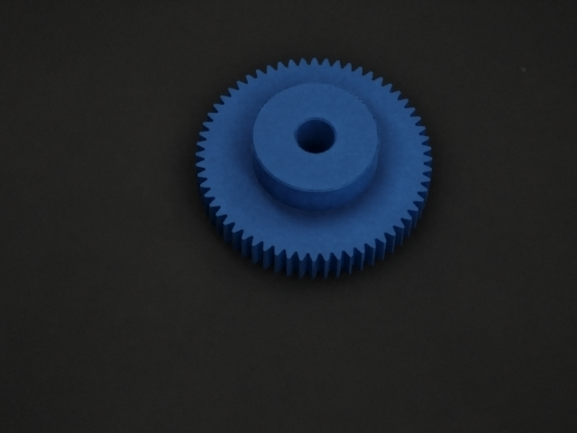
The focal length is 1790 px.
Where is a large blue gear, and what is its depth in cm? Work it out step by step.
Pixel: (334, 159)
Opposite edges: (196, 168), (431, 168)
Size in pixels = 431 − 196 = 235 px
Actual size ≈ 6.2 cm
Depth = focal length × actual size / size in pixels = 1790 × 6.2 / 235 = 47.2 cm
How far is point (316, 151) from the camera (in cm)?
48.1
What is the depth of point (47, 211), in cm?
47.5
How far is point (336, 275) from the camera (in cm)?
46.6
